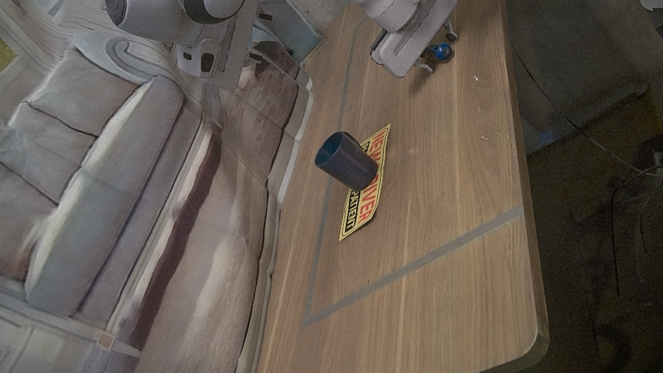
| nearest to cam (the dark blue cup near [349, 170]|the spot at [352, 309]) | The spot at [352, 309] |
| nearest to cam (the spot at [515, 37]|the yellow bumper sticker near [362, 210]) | The yellow bumper sticker near [362, 210] |
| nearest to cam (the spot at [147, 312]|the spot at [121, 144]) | The spot at [147, 312] |
